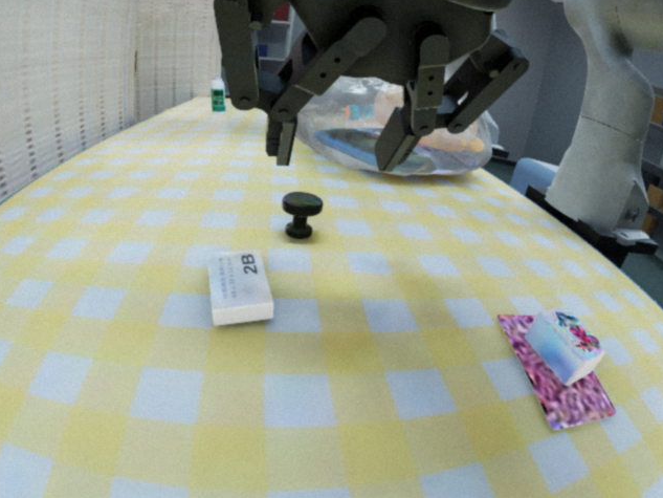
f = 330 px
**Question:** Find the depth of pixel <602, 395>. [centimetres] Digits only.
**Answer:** 13.2

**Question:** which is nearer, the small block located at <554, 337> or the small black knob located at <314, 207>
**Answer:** small block

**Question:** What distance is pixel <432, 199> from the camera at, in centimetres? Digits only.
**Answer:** 36.8

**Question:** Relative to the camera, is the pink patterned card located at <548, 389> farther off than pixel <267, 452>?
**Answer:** Yes

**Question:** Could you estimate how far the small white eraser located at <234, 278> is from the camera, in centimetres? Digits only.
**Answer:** 17.4

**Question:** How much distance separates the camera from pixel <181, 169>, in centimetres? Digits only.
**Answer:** 35.1

